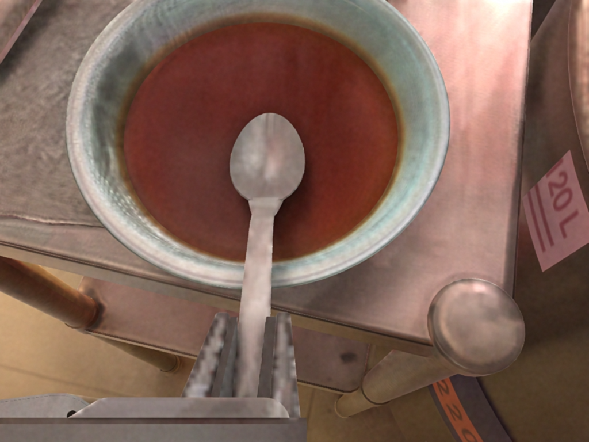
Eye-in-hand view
Estimate depth: the spot at x=129, y=91. Use centimeters.
Answer:
approximately 26.4 centimeters
Any idea how far the spot at x=290, y=69 is from the spoon at pixel x=253, y=163? Use centimeters.
Answer:
approximately 6.5 centimeters
Does the spot at x=256, y=136 fall at a range of less than 60 centimeters from the camera? True or false?
Answer:
true
